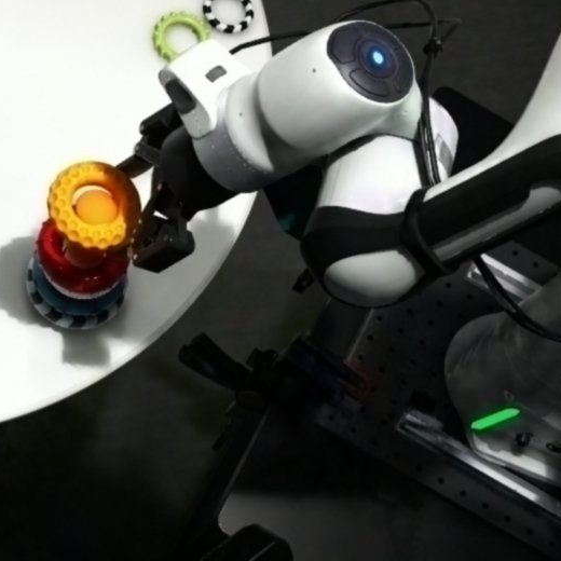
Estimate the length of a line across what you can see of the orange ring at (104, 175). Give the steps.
Physical size ≈ 8.6 cm
Edges: (55, 227), (132, 182)
Size in pixels = √((132 - 55)² + (227 - 182)²) = 89 px
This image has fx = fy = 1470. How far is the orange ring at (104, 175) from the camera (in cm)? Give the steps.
Depth = focal length · physical size / size in pixels = 1470 · 8.6 / 89 = 142.0 cm
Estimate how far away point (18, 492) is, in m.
2.52
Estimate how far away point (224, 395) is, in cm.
264.9
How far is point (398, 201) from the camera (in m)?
1.09
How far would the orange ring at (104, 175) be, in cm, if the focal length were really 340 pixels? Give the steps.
Depth = focal length · physical size / size in pixels = 340 · 8.6 / 89 = 32.9 cm
